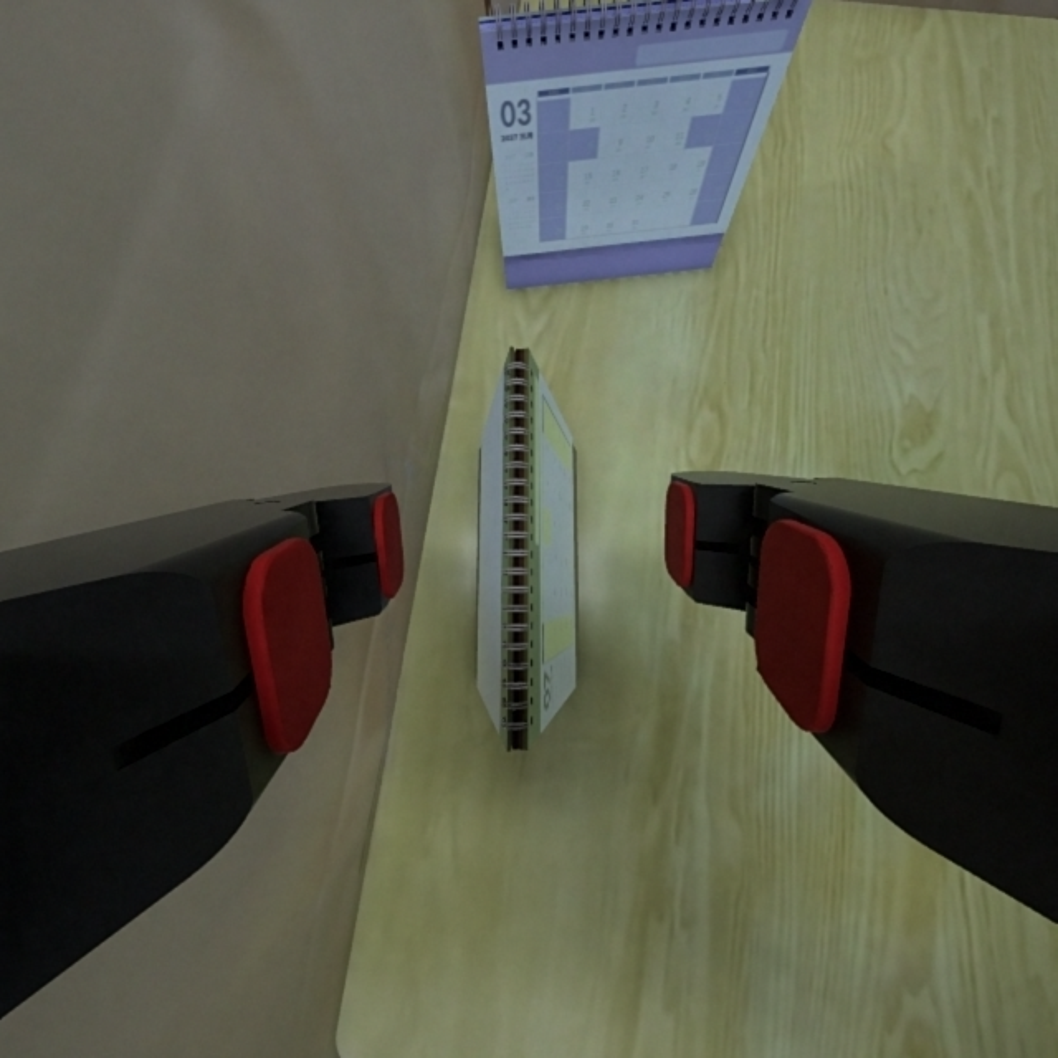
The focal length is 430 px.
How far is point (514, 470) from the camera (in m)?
0.207
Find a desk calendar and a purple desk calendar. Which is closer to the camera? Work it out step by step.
Desk calendar: pixel (516, 548), depth ≈ 20.2 cm
Purple desk calendar: pixel (629, 190), depth ≈ 32.8 cm
Depths: 20.2 < 32.8
Closer: desk calendar
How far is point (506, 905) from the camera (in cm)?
32.5
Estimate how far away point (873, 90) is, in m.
0.422
